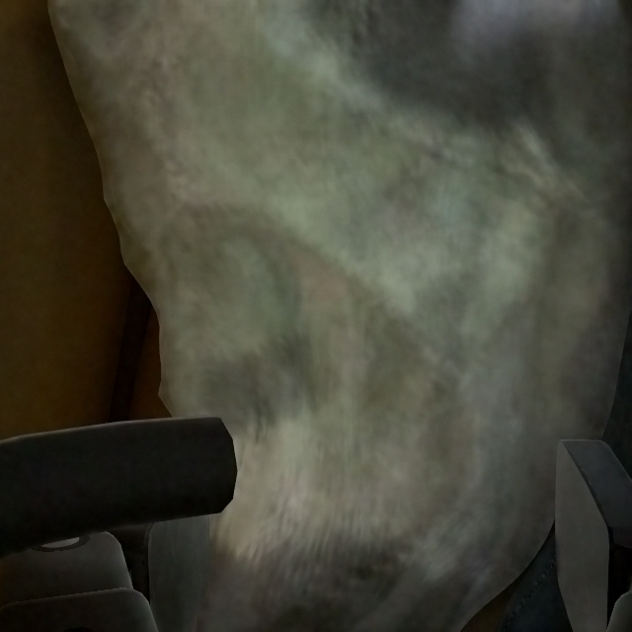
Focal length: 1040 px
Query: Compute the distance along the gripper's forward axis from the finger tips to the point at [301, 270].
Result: Roughly 4.4cm.
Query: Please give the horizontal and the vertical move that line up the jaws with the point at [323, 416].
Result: About 1.1cm left and 0.1cm up.
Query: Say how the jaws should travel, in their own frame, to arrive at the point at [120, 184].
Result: 4.9cm left, 4.4cm up and 5.3cm forward in the gripper frame.
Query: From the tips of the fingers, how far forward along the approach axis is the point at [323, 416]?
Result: Approx. 4.6cm.
